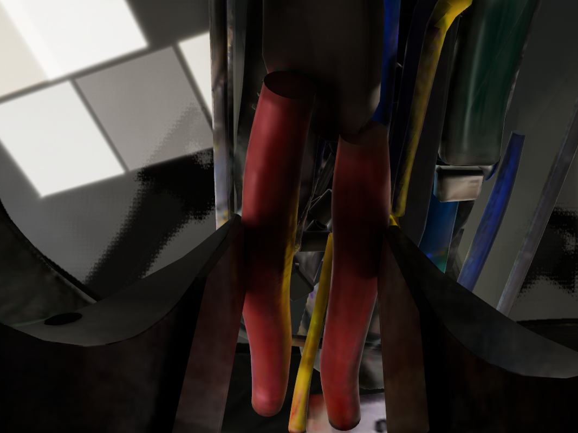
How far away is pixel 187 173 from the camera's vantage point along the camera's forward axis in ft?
0.760

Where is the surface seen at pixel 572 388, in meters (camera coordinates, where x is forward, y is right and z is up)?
(0.041, 0.024, -0.015)

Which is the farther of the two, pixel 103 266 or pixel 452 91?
pixel 103 266

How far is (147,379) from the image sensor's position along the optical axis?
74mm

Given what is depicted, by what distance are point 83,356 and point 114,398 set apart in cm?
1.2

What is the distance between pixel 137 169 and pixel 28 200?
61 mm

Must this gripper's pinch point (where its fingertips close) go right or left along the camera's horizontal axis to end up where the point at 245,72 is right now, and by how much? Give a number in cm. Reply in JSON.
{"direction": "left", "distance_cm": 2.1}

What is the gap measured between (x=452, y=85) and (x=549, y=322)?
0.550 ft

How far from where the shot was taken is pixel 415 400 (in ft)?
0.295

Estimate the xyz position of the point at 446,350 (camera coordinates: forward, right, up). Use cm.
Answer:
(7.8, 2.5, -2.1)

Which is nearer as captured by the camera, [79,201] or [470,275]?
[470,275]

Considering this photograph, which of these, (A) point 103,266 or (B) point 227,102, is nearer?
(B) point 227,102

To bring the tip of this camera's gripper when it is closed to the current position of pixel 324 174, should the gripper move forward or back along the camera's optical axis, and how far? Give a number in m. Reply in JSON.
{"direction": "forward", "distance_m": 0.040}

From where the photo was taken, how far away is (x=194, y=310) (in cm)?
9.2

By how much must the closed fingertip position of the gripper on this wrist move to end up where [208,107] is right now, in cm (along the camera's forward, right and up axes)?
(7.0, -4.1, 4.6)

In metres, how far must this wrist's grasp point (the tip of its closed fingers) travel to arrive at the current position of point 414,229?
0.057

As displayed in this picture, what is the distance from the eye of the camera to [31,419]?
0.145ft

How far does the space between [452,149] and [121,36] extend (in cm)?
13.4

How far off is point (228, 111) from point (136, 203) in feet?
0.323

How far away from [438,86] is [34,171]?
18.8 centimetres

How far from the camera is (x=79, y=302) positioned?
0.932ft

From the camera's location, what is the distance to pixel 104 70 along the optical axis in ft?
0.679

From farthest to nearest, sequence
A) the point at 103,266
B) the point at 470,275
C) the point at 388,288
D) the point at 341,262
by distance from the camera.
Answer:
1. the point at 103,266
2. the point at 470,275
3. the point at 341,262
4. the point at 388,288

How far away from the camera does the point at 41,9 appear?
19.5 centimetres

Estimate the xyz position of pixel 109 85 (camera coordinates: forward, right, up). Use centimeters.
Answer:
(21.1, -7.5, 5.5)

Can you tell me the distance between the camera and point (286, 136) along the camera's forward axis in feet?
0.371

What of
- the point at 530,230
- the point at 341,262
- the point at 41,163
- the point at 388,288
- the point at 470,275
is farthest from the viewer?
the point at 41,163
